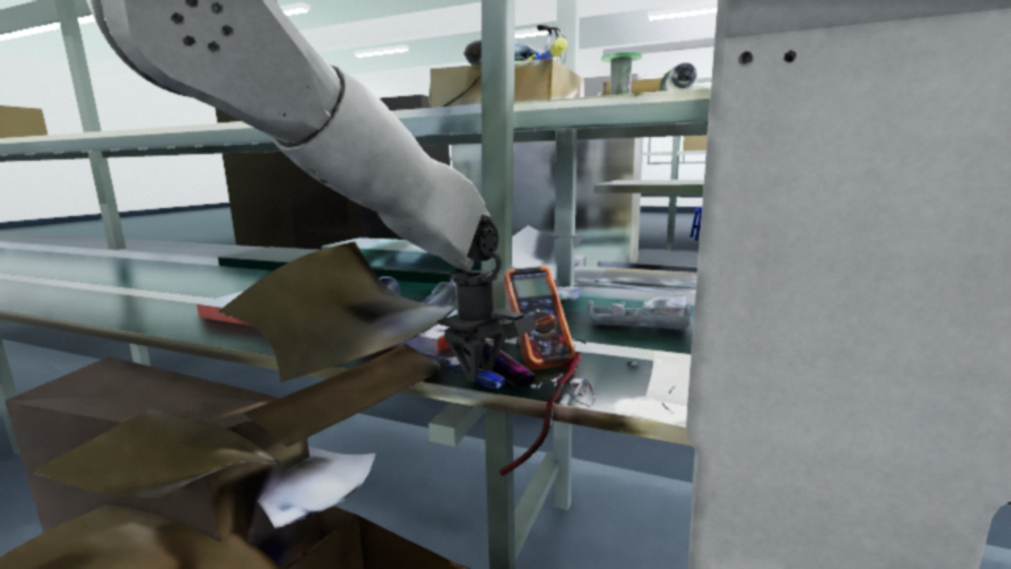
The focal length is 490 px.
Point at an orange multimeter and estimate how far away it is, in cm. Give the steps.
Position in the image: (525, 289)
Opposite edges: (522, 268), (550, 367)
Size in the image = √((550 − 522)² + (367 − 268)²) = 103 px
True size ≈ 18.8 cm
Distance from the camera = focal length × true size ÷ size in the image = 490 × 18.8 ÷ 103 = 89.4 cm
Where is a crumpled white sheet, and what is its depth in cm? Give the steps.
Position in the image: (295, 501)
Opposite edges: (274, 526), (346, 454)
Size in the image = √((346 − 274)² + (526 − 454)²) = 102 px
True size ≈ 18.3 cm
Distance from the camera = focal length × true size ÷ size in the image = 490 × 18.3 ÷ 102 = 87.9 cm
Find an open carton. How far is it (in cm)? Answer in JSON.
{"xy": [78, 416], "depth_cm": 87.5}
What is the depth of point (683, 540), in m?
1.42
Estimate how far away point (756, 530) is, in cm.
34.1
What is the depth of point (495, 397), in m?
0.74
